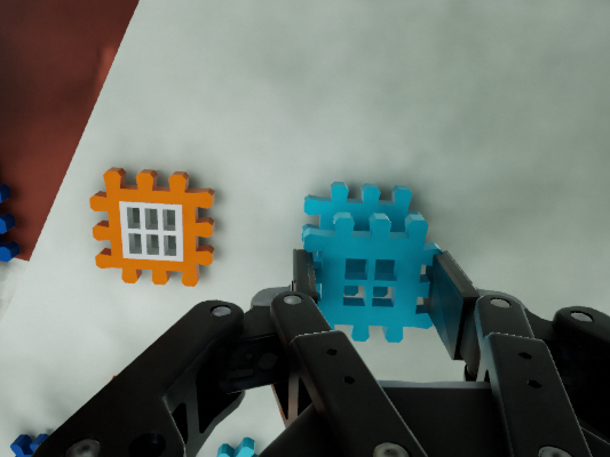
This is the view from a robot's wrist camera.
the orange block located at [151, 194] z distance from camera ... 0.180 meters
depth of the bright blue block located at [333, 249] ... 0.160 meters
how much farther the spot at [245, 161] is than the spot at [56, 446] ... 0.109 meters
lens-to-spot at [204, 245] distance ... 0.195 meters
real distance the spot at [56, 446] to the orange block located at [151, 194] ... 0.118 meters
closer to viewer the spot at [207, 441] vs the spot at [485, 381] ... the spot at [485, 381]
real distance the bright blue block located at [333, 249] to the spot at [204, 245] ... 0.063 meters
